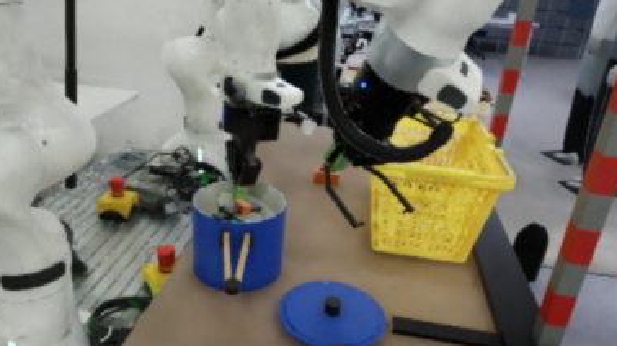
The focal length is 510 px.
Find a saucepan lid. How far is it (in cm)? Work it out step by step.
Pixel: (359, 327)
Edge pixels: (279, 316), (385, 316)
Size in pixels = 385 - 279 = 106 px
Physical size ~ 16.1 cm
Distance = focal length * physical size / size in pixels = 510 * 16.1 / 106 = 77.5 cm
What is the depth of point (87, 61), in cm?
255.0
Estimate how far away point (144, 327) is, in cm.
73.1
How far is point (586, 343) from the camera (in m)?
2.080
